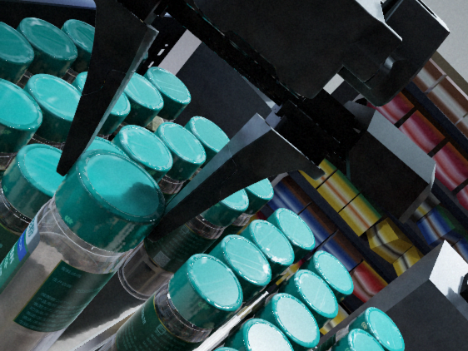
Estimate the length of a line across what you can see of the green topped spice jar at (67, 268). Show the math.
True size ~ 4.1 cm
Endpoints: (24, 231), (97, 293)
Size in the image = sqrt((97 - 24)**2 + (293 - 231)**2) = 96 px
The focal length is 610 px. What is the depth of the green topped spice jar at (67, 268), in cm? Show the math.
Distance from the camera = focal length * true size / size in the image = 610 * 4.1 / 96 = 26.1 cm
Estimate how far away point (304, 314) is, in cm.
40.3
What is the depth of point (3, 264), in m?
0.267
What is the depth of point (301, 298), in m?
0.415
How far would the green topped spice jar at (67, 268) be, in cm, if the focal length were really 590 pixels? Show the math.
Distance from the camera = focal length * true size / size in the image = 590 * 4.1 / 96 = 25.2 cm
